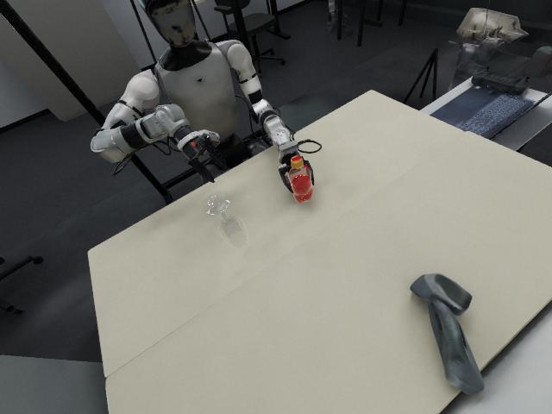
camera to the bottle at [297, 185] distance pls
0.627 m.
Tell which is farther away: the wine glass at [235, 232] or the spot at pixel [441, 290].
The wine glass at [235, 232].
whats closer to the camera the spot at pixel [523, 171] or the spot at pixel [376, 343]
The spot at pixel [376, 343].
